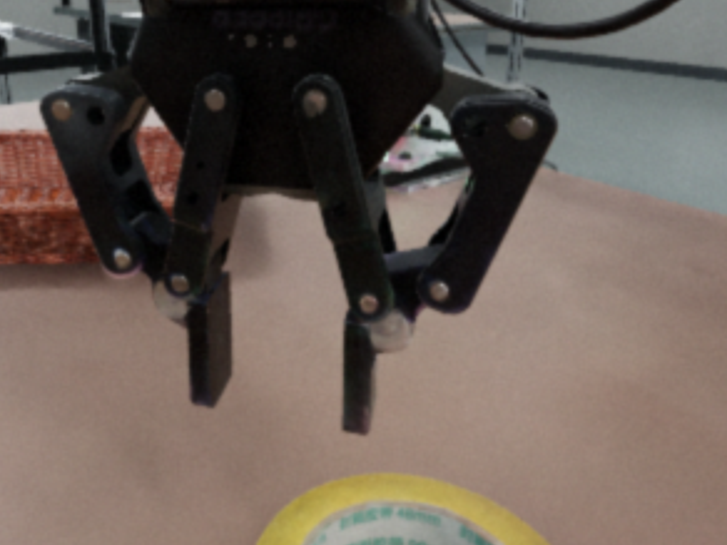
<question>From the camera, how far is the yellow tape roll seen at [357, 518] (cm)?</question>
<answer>Maybe 28.4 centimeters.</answer>
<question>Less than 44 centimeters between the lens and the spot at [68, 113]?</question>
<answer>yes</answer>
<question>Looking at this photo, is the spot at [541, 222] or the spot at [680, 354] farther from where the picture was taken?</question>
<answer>Looks like the spot at [541, 222].</answer>
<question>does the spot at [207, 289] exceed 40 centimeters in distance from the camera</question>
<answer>no</answer>
